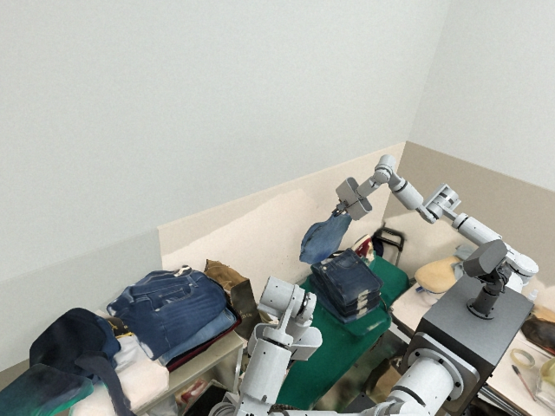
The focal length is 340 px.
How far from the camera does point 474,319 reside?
0.887 meters

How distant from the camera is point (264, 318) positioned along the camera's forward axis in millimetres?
1393

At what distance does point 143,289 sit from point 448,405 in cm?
87.7

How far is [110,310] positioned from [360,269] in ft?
3.971

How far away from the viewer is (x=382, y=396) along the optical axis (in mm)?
1915

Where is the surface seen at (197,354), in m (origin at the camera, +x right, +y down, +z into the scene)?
(-0.238, 0.436, 0.999)

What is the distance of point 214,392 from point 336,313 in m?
0.711

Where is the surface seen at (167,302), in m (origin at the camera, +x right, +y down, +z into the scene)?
(-0.323, 0.279, 0.992)

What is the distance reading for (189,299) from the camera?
1015mm

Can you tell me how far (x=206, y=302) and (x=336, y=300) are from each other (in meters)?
0.812

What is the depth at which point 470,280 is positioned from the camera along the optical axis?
1017 millimetres

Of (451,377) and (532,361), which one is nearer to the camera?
(451,377)

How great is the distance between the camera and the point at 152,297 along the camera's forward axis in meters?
1.004

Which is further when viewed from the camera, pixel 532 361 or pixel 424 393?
pixel 532 361

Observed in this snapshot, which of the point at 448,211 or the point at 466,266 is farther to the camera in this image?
the point at 448,211

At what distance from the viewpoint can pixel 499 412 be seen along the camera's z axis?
1.590 metres

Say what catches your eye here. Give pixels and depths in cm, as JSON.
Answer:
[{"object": "jeans", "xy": [154, 314], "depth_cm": 95.9}]

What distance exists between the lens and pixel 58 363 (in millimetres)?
752
